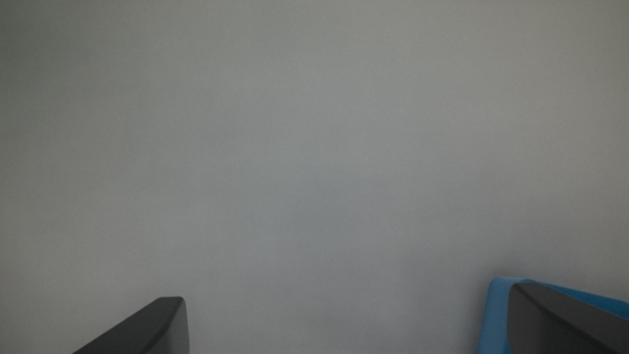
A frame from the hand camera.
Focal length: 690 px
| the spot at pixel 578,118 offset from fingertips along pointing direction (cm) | 7.3 |
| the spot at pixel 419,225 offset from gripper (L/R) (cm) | right by 2.4 |
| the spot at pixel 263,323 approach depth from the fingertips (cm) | 5.3 |
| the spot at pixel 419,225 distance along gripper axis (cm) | 6.2 |
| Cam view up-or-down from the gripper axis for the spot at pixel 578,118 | up |
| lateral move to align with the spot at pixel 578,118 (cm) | right by 6.6 |
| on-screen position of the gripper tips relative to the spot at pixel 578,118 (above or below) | below |
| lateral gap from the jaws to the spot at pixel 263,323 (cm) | left by 1.6 |
